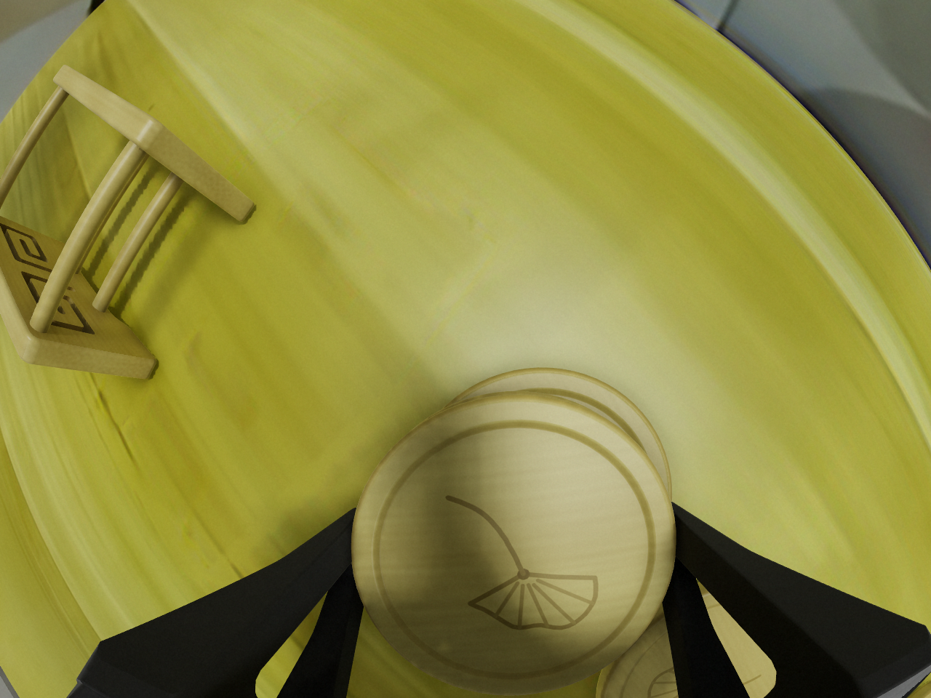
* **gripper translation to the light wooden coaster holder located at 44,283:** 0.17m to the left, 0.06m up, 0.02m forward
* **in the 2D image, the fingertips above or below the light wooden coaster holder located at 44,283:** below
